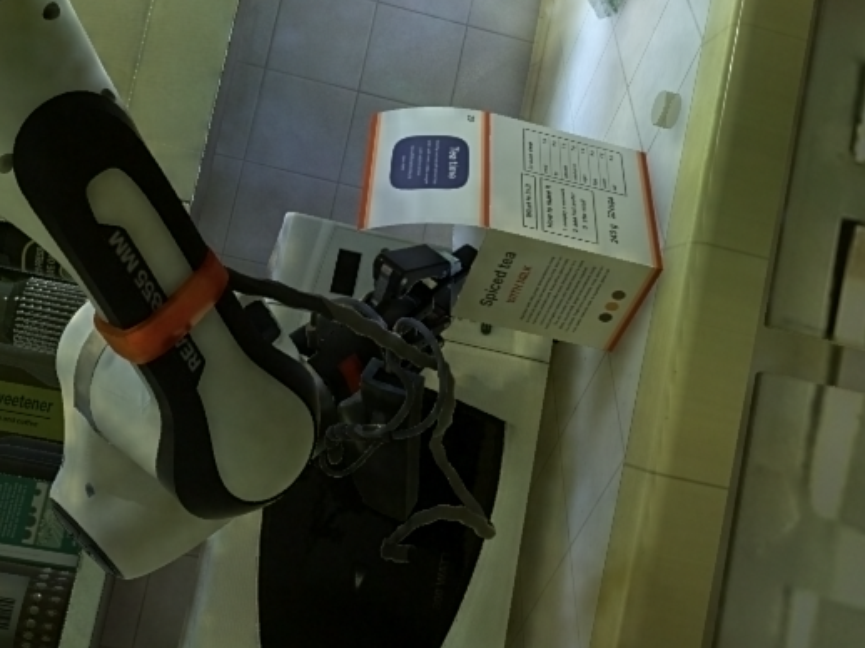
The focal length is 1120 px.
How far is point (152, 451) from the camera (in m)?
0.600
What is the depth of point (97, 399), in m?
0.637
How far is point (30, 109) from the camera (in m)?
0.508
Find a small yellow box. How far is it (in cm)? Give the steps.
Position in the image: (10, 399)
Opposite edges: (15, 432), (23, 386)
Span in the image = √((23 − 15)² + (432 − 386)²) = 47 px
True span ≈ 4.6 cm
Distance = focal length × true span / span in the image = 1120 × 4.6 / 47 = 109.6 cm
